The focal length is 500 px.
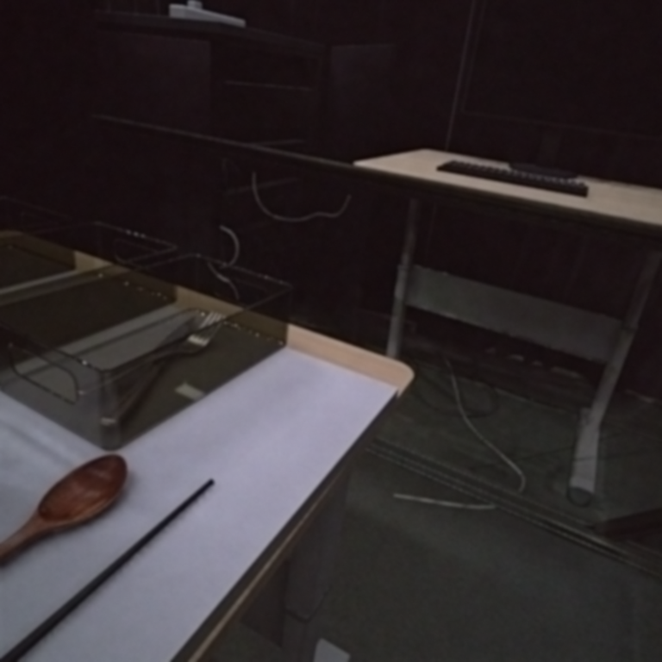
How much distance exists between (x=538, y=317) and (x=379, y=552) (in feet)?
2.94

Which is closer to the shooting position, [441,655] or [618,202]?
[441,655]

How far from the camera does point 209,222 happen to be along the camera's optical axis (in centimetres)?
166.2

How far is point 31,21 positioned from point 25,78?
0.17 metres

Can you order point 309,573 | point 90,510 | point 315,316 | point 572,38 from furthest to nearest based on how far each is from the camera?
point 315,316, point 572,38, point 309,573, point 90,510

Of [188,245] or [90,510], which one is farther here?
[188,245]

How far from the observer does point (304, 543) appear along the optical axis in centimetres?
54.1

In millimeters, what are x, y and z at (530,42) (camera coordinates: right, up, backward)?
(542, 783, -1364)

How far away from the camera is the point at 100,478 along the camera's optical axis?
0.36 meters

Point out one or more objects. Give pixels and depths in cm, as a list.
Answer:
- brown wooden spoon (103, 477): 36.5 cm
- dark chopstick (24, 644): 25.6 cm
- see-through plastic bin (91, 344): 53.0 cm

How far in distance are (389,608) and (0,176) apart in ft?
5.94

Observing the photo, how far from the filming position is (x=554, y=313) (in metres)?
1.56

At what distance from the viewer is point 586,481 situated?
54.26 inches

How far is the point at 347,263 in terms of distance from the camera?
74.40 inches

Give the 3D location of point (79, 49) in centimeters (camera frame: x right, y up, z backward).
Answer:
(-71.7, 80.3, -143.4)

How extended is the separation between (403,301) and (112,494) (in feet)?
4.89

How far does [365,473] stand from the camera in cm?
135.1

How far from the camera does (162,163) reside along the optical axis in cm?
165.8
